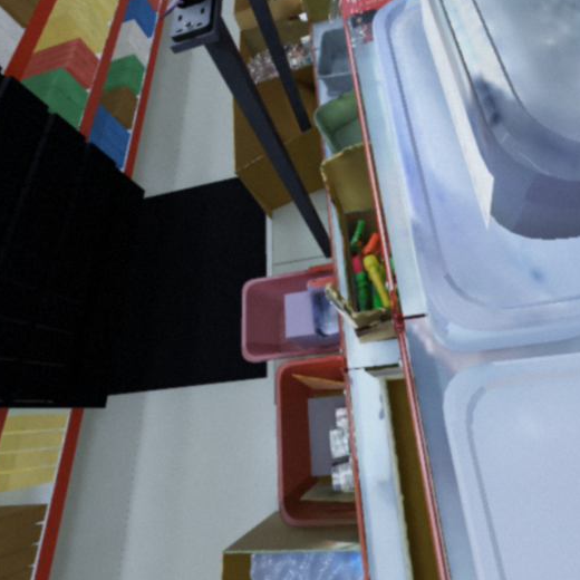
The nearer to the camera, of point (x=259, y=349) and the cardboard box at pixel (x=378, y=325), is the cardboard box at pixel (x=378, y=325).
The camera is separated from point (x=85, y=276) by 1.54 meters.
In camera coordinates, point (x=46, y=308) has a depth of 1.37 meters.
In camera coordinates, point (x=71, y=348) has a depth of 1.45 meters.
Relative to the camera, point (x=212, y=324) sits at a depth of 1.57 meters.
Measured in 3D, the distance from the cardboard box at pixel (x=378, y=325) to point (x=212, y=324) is 1.25 meters.
